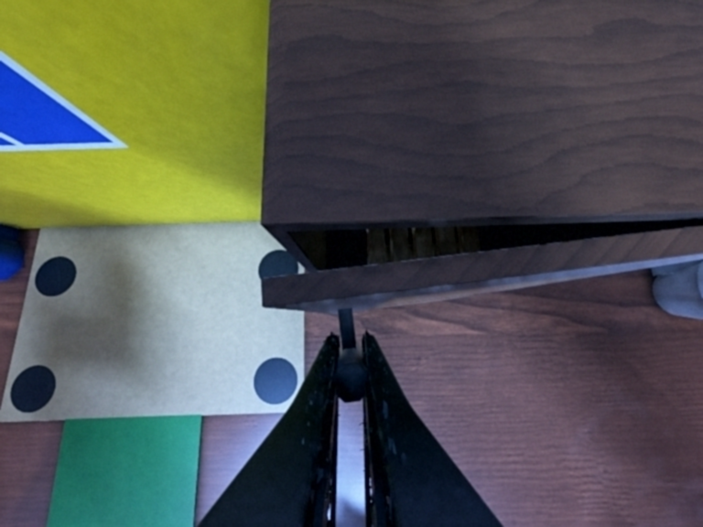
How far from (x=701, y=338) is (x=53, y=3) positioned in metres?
0.429

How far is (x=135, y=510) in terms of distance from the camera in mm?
190

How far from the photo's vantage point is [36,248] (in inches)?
9.06

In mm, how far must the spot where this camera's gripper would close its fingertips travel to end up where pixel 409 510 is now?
57

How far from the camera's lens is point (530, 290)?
0.738ft

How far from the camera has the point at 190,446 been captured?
0.651 feet

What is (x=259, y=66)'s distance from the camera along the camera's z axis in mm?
91

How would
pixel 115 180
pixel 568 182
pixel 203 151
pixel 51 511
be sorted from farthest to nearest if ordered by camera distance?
pixel 51 511 > pixel 115 180 > pixel 203 151 > pixel 568 182

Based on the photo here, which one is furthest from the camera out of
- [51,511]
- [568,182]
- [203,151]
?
[51,511]

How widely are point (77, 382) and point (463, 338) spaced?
32.0 centimetres

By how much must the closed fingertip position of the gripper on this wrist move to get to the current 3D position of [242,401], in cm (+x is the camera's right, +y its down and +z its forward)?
(-8.7, 8.0, 11.1)

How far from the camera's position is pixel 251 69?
3.62 inches

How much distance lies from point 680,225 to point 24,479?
0.400 metres

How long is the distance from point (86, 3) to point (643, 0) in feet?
0.455

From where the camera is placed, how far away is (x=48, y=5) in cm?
7.2

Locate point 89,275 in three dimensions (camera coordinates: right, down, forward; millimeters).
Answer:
(-231, 11, 225)

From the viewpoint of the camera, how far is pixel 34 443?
0.663 feet

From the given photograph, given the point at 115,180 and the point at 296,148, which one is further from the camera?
the point at 115,180

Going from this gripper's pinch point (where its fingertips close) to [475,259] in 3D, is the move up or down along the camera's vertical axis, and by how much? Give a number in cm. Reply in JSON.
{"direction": "up", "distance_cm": 3.1}

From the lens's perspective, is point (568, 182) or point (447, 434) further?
point (447, 434)

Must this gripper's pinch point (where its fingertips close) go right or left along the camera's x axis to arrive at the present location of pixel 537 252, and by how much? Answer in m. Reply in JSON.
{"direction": "right", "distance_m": 0.032}

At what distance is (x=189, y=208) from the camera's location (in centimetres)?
20.4

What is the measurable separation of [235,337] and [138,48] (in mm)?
188

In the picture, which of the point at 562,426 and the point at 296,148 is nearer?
the point at 296,148

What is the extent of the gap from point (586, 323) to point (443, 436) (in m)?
0.156

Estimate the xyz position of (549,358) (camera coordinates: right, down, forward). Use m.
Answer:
(0.166, 0.079, 0.214)

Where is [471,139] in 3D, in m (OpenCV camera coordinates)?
(0.023, -0.023, 0.048)
